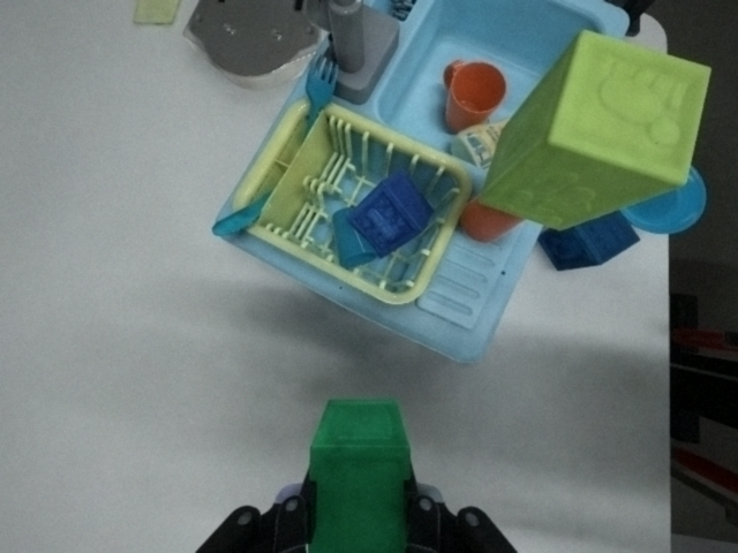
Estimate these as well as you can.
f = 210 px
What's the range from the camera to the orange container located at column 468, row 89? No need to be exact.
25 cm

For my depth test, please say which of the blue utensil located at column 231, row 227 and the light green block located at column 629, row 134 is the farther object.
the blue utensil

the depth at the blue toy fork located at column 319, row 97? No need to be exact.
19 cm

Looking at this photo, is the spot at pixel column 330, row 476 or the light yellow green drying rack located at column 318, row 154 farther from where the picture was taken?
the light yellow green drying rack located at column 318, row 154

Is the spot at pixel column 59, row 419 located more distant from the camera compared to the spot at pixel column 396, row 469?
yes

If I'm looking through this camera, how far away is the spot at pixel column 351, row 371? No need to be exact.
27 cm

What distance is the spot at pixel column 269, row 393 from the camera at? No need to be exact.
27 cm

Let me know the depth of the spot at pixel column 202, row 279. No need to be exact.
28 cm

